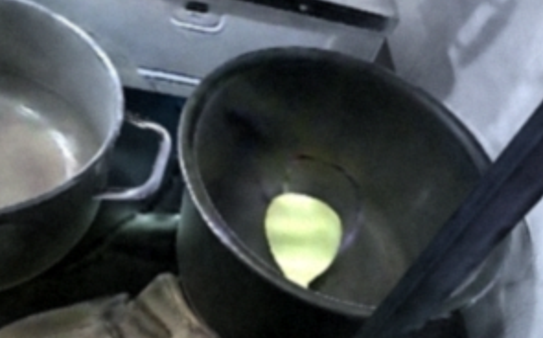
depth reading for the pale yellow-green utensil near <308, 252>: 565mm.
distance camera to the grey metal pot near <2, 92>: 542mm.
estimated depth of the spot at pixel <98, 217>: 544mm.
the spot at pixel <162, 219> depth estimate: 560mm.
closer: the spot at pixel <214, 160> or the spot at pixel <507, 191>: The spot at pixel <507, 191>.
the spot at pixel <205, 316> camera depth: 471mm.
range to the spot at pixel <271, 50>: 508mm.
